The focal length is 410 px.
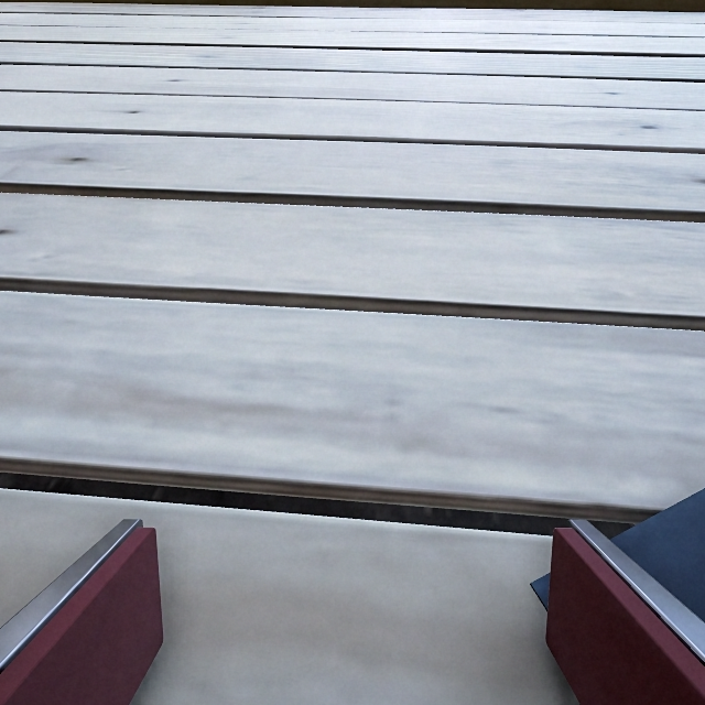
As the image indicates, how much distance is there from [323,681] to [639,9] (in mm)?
732

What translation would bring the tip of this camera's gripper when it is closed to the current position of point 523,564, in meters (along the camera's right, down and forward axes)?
(0.036, 0.002, 0.012)

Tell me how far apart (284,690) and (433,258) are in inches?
5.45

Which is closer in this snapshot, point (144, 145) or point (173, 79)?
point (144, 145)

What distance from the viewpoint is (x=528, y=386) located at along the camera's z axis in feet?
0.387

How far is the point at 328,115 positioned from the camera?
25.9 centimetres

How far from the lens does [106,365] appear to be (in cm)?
12.4

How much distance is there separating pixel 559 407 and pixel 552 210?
0.375 feet

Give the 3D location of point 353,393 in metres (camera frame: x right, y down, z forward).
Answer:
(0.000, 0.012, 0.117)

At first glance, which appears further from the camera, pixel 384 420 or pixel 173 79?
pixel 173 79

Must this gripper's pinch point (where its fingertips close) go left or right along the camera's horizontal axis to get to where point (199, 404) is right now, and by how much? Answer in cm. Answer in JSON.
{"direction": "left", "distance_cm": 4.3}

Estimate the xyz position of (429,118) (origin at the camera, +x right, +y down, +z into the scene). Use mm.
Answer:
(48, -147, 255)

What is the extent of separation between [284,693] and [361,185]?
7.47 inches

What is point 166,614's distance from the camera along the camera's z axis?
8.0 cm

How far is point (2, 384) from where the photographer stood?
0.119m

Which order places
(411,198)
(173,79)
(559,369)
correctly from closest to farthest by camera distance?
(559,369), (411,198), (173,79)

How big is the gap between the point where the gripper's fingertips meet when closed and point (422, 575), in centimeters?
1.8

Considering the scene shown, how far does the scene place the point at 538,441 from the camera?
0.106 metres

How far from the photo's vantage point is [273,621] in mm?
80

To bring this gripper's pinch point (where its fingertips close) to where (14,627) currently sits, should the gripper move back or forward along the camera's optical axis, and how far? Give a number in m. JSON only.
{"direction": "back", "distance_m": 0.025}

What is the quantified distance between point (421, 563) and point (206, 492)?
46.1 centimetres

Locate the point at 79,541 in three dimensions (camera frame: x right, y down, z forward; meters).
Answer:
(-0.060, 0.042, 0.090)

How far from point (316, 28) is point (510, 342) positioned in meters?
0.470

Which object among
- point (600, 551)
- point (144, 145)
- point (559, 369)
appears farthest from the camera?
point (144, 145)

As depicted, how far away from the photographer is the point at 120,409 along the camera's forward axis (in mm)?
113

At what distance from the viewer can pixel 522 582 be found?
84mm

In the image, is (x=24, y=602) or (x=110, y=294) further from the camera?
(x=110, y=294)
